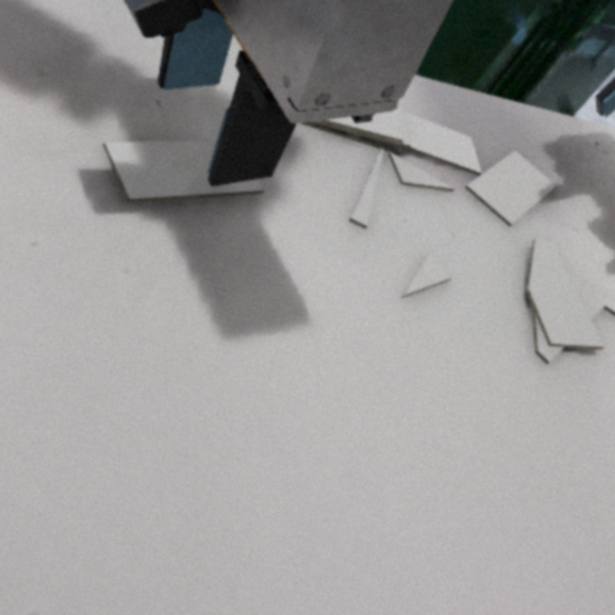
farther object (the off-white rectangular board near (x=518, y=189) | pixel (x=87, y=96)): off-white rectangular board near (x=518, y=189)
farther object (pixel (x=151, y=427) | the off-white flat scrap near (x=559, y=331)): off-white flat scrap near (x=559, y=331)
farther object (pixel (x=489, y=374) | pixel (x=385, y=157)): pixel (x=385, y=157)
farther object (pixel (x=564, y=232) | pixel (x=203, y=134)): pixel (x=564, y=232)
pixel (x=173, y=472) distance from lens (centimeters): 27.6
